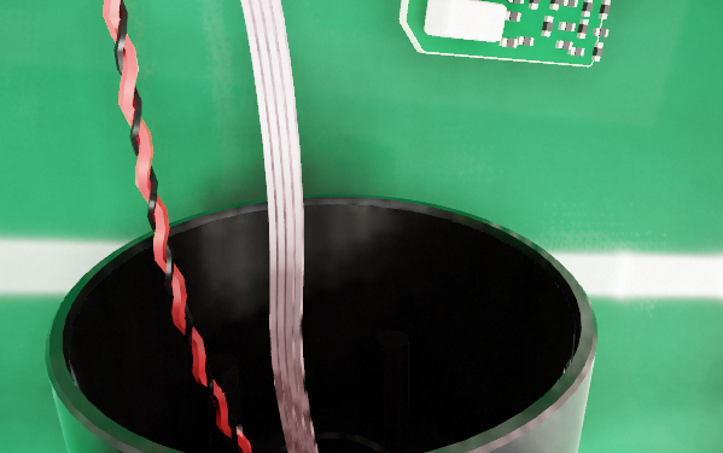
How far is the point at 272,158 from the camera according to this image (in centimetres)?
6.6

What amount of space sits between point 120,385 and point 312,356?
0.033 metres

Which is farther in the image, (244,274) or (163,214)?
(244,274)

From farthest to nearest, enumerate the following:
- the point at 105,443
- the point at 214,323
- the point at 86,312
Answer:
the point at 214,323
the point at 86,312
the point at 105,443

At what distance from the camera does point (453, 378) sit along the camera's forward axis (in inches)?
3.83

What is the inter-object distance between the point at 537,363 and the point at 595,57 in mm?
40

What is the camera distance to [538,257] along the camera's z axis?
7.8 centimetres

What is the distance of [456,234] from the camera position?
0.294 feet

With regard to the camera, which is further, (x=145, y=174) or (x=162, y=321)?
(x=162, y=321)

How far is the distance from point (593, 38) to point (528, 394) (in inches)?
1.83

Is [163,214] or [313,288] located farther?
[313,288]

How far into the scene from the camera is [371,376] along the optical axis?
105 millimetres

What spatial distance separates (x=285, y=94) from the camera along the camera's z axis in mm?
63

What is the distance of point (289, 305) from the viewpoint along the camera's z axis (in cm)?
7.2

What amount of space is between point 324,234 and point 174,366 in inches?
1.10

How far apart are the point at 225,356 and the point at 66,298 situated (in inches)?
1.02

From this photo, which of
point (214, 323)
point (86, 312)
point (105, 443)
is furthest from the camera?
point (214, 323)

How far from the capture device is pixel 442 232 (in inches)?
3.58

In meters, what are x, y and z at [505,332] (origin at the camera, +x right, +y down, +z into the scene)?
(0.019, 0.014, 0.086)

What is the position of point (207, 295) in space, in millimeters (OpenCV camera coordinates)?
(-22, 10, 92)

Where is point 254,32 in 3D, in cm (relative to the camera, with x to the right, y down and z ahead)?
(-1.0, -1.8, 6.1)

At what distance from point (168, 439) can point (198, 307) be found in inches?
0.74

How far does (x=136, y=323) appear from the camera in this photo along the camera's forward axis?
8.2 cm
